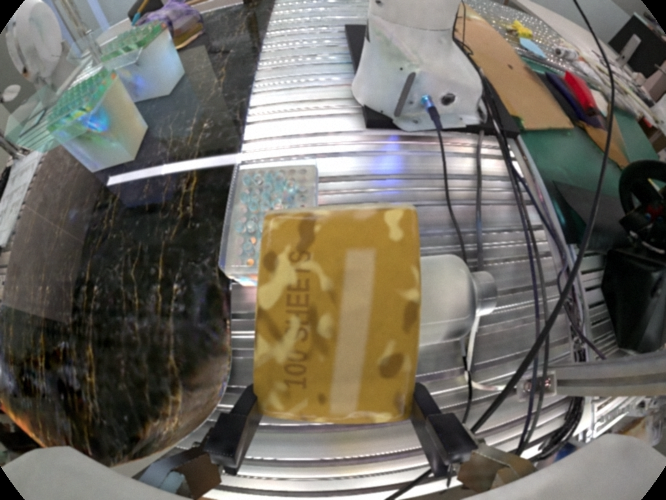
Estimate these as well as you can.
deeper of the tall tip box @ (121,54) and the spot at (566,72) = The spot at (566,72).
true distance the tall tip box @ (121,54) to the mottled yellow-brown package @ (322,278) = 47.8 centimeters.
range to the mottled yellow-brown package @ (322,278) = 13.5 centimeters.
the spot at (122,217) observed depth = 31.5 centimeters.
the spot at (348,366) camera distance = 12.1 centimeters.
the spot at (451,161) distance to camera = 34.2 centimeters.
the spot at (541,450) depth value = 20.1 centimeters.
distance camera to the spot at (224,454) = 7.2 centimeters.
